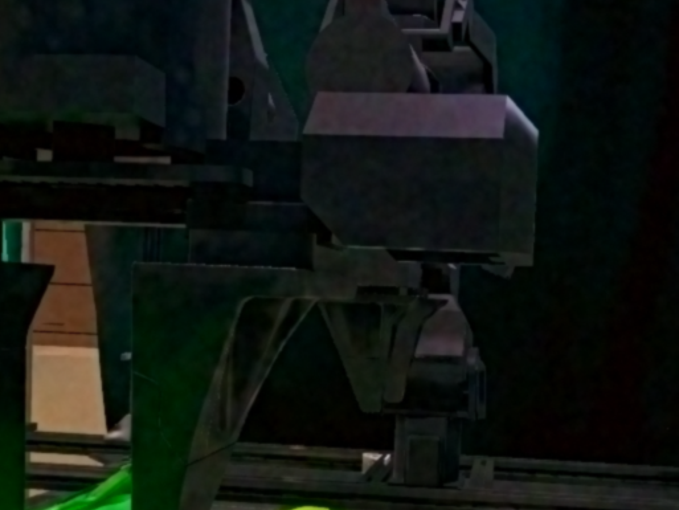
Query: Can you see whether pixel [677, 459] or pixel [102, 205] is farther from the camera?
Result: pixel [677, 459]
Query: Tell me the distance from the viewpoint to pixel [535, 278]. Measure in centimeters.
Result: 91.8 cm
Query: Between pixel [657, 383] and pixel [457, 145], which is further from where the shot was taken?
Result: pixel [657, 383]
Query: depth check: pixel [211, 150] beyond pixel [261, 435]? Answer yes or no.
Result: no
